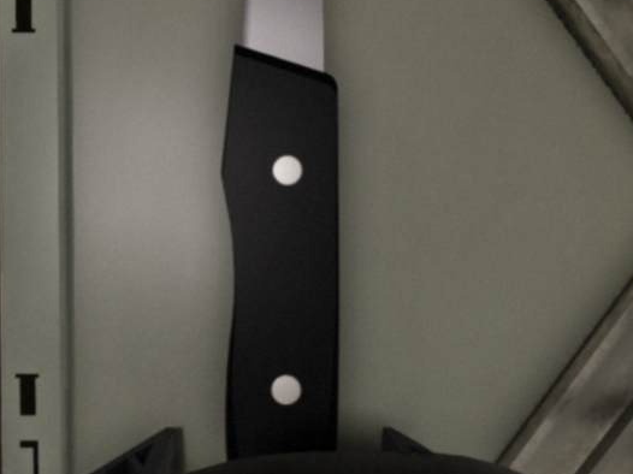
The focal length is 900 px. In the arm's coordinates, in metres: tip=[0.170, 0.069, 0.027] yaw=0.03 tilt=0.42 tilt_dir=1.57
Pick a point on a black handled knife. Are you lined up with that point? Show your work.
Black handled knife: pixel (277, 19)
Spot straight below the gripper: (276, 430)
Gap right in the image: about -0.001 m
Gap up in the image: about 0.080 m
Image right, in the arm's axes = (cos(yaw), sin(yaw)) = (cos(0.03), sin(0.03)) = (1.000, 0.030)
Image up, in the arm's axes = (-sin(yaw), cos(yaw)) = (-0.030, 1.000)
Move = gap right * image right + gap up * image up = -0.001 * (1.000, 0.030) + 0.080 * (-0.030, 1.000) = (-0.003, 0.080) m
New position = tip + move = (0.170, 0.069) + (-0.003, 0.080) = (0.167, 0.149) m
Distance to move = sqrt((-0.003)^2 + 0.080^2) = 0.080 m
Lined up (within 0.02 m)? 0.080 >= 0.02, so no
